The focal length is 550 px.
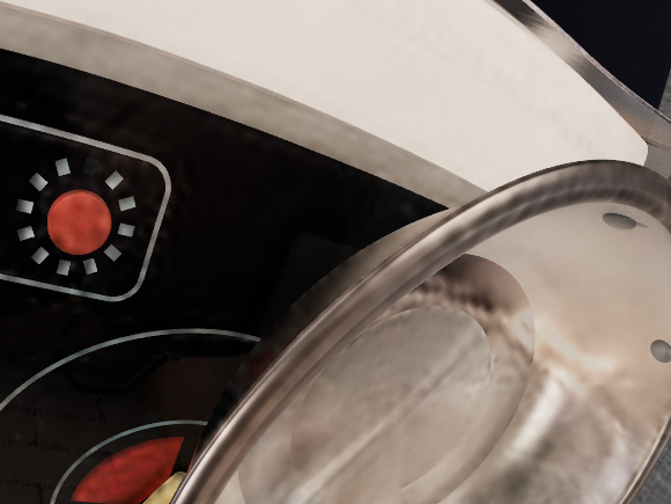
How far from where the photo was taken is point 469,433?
10.3cm

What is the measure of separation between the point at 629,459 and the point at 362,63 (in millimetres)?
98

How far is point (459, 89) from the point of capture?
128mm

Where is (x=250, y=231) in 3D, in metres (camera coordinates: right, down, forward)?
(-0.017, -0.004, 0.109)

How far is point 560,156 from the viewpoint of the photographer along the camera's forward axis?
0.505ft

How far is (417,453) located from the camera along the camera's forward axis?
0.098 meters

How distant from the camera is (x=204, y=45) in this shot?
0.315 ft

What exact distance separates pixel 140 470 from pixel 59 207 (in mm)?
67

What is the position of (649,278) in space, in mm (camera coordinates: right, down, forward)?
(51, 3, 79)

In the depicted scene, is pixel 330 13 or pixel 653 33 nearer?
pixel 330 13

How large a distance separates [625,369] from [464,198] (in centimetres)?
5.8

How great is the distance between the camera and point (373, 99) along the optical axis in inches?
4.62

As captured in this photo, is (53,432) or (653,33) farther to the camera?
(653,33)

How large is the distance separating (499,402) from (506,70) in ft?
0.270

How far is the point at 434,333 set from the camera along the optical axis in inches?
3.43

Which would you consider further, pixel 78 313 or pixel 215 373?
pixel 215 373

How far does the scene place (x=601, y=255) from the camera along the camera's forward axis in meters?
0.081
